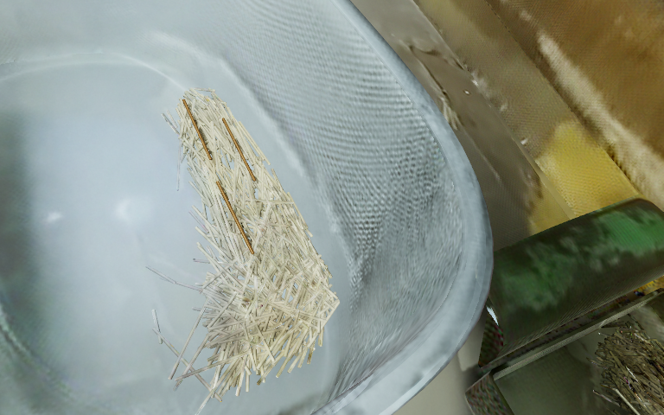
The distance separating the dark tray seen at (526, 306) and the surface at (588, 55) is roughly 114 millimetres.
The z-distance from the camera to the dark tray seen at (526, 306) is 123 millimetres.
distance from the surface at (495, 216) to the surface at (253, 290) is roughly 103 millimetres
